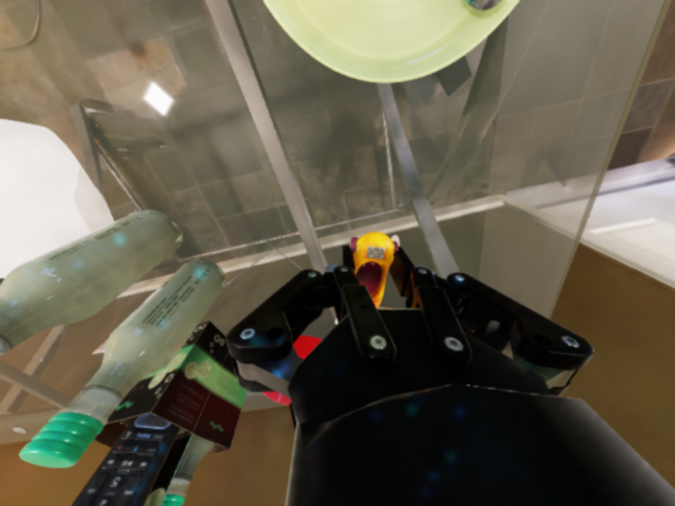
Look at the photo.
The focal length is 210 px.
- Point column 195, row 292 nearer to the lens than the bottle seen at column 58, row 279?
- No.
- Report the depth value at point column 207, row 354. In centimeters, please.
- Around 28 cm.
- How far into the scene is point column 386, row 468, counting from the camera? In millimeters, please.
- Around 32 mm.
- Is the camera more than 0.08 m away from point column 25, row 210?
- Yes.
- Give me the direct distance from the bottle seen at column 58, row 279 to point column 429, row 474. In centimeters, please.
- Around 21 cm.
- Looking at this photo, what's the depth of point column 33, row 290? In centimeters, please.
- Around 12 cm.
